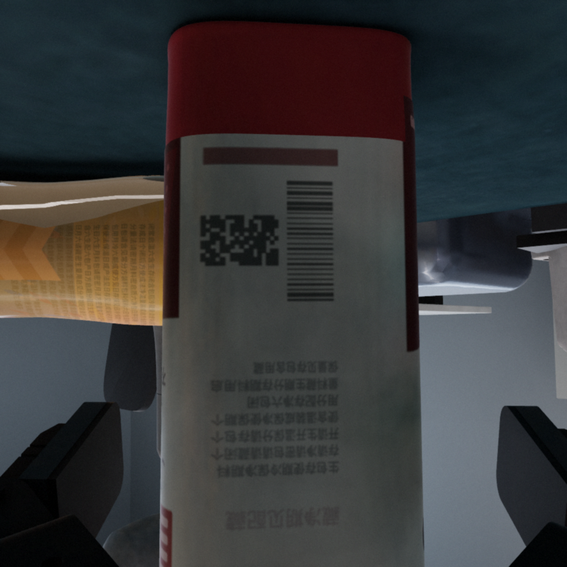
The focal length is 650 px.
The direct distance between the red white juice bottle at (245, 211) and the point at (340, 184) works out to 0.022 metres.
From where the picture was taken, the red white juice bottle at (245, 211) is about 0.138 metres away.
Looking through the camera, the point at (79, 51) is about 0.159 metres away.
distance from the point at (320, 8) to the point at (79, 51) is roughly 0.062 metres
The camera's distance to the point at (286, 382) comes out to 0.136 metres.
